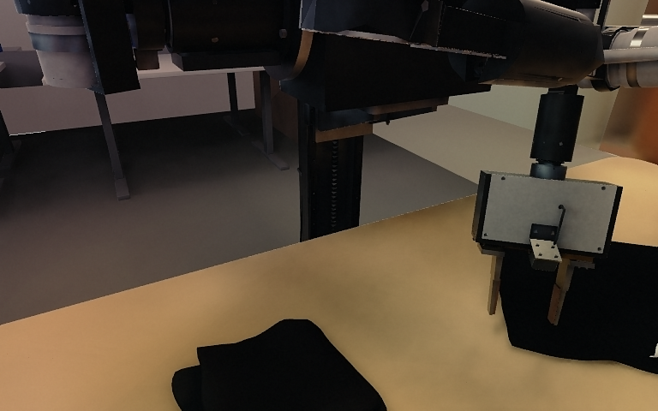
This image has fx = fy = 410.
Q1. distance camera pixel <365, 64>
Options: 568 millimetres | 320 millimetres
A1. 568 millimetres

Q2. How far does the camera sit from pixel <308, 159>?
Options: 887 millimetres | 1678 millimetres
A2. 887 millimetres

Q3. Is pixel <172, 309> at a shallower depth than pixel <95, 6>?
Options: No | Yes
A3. No

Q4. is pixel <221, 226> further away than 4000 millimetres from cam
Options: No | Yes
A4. No

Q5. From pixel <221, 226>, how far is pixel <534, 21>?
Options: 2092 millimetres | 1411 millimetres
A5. 2092 millimetres

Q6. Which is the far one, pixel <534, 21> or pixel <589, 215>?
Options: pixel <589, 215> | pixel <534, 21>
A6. pixel <589, 215>

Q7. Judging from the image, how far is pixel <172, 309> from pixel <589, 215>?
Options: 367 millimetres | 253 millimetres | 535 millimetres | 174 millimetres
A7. 535 millimetres

